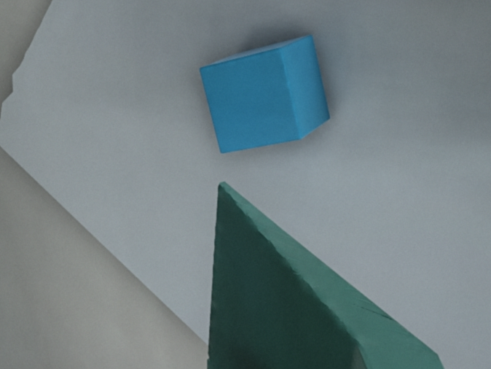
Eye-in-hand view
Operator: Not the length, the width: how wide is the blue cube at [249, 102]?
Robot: about 2.7cm
